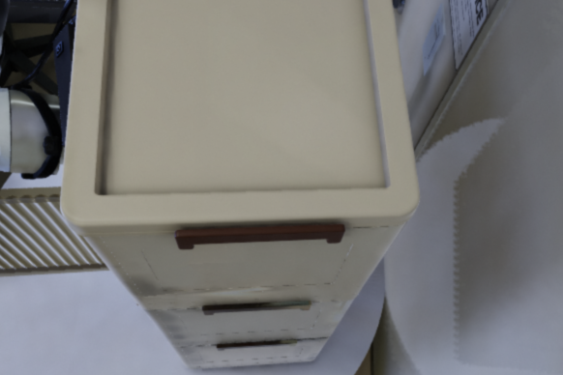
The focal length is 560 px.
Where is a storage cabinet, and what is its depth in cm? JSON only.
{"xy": [217, 325], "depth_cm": 81.6}
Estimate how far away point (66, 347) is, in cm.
116.8
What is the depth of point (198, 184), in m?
0.461
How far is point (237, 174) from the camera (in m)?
0.469
